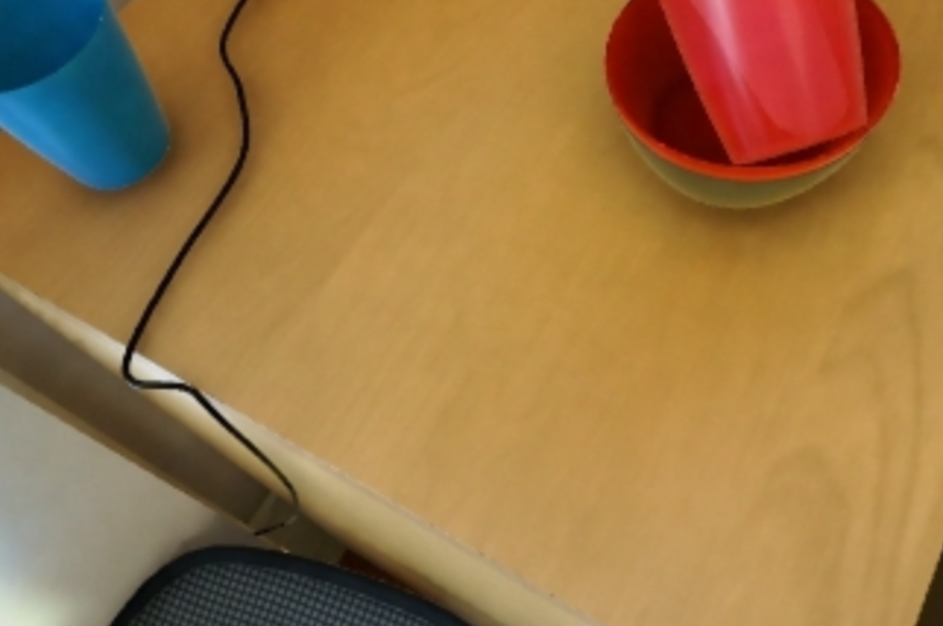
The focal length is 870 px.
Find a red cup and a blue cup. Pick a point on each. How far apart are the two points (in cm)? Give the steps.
Red cup: at (721, 10), depth ≈ 32.7 cm
Blue cup: at (4, 36), depth ≈ 40.6 cm
Offset across the image ≈ 31.7 cm
Depth offset = 40.6 - 32.7 = 7.9 cm
Distance = sqrt(offset across the image^2 + depth offset^2) = sqrt(31.7^2 + 7.9^2) = 32.7 cm
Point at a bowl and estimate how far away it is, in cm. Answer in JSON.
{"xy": [716, 185], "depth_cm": 34.8}
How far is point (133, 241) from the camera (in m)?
0.419
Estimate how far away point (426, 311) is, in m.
0.381
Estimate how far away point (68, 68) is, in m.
0.361
